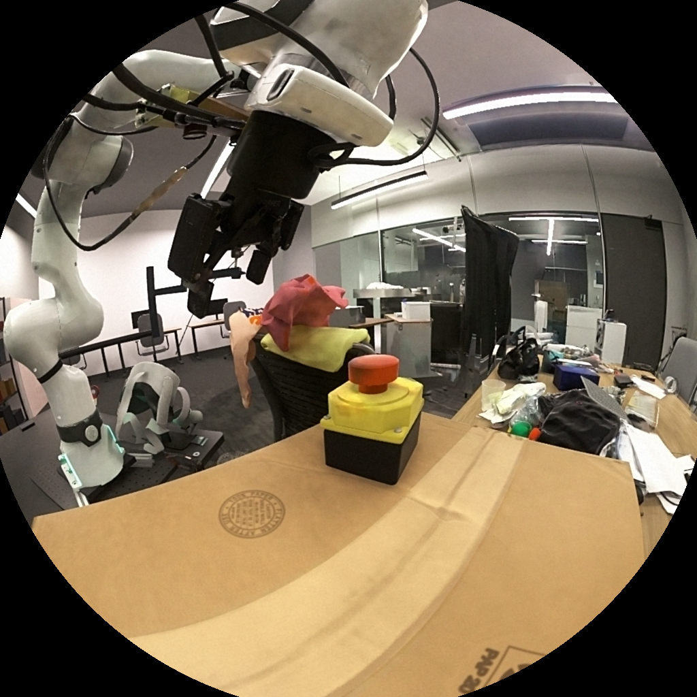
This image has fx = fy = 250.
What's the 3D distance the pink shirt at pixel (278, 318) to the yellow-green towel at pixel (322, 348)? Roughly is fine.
8 centimeters
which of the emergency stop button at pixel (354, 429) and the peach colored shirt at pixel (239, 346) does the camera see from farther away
the peach colored shirt
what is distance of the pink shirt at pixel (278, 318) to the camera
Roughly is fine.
38 centimeters
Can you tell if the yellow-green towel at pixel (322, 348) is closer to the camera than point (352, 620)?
nope
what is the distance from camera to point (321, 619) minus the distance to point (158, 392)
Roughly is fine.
-39 centimeters
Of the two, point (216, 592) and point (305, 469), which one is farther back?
point (305, 469)
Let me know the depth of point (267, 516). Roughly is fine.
15 centimeters
